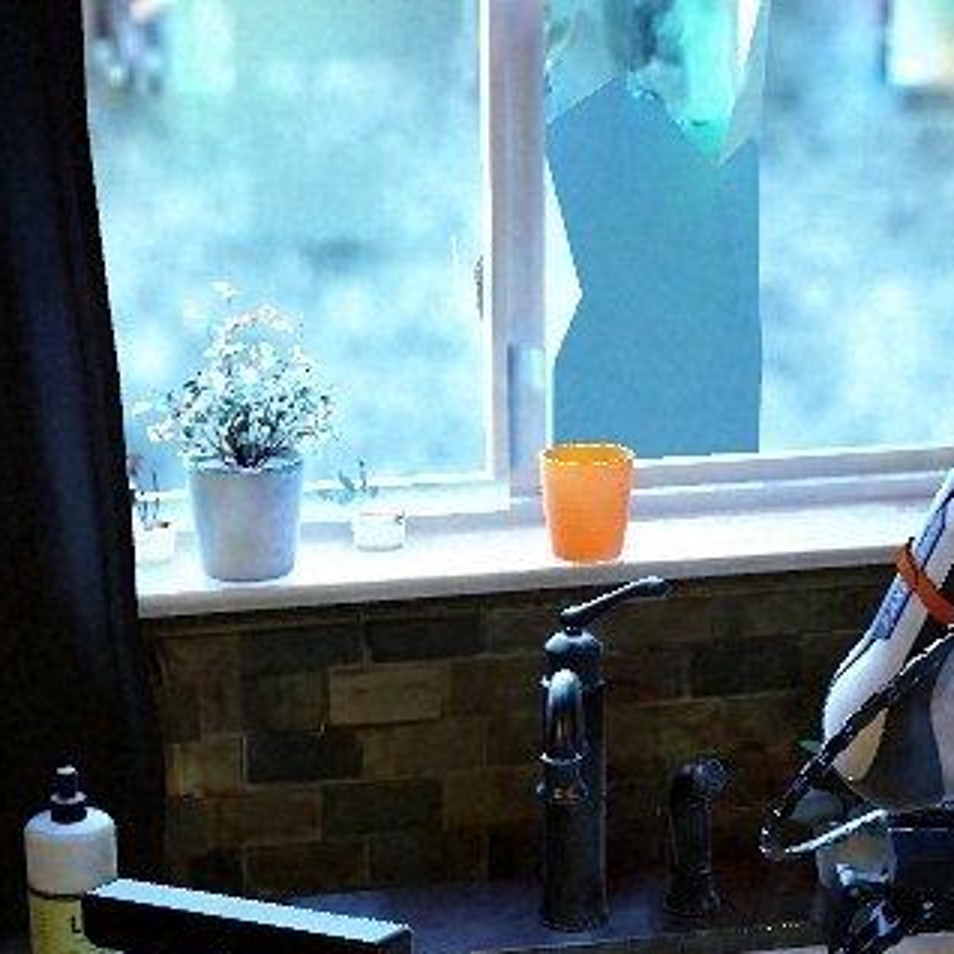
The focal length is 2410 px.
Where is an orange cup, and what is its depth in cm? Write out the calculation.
Position in the image: (592, 493)
Edges: (543, 504), (630, 504)
Size in pixels = 630 - 543 = 87 px
Physical size ≈ 6.8 cm
Distance from the camera = focal length · physical size / size in pixels = 2410 · 6.8 / 87 = 188.4 cm
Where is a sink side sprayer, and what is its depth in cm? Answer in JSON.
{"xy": [694, 889], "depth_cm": 191.3}
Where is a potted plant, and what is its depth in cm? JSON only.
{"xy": [253, 544], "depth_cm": 186.2}
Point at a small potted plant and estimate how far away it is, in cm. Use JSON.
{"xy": [148, 544], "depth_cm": 191.0}
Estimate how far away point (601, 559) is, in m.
1.906
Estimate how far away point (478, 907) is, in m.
1.942
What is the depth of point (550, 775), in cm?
163.1
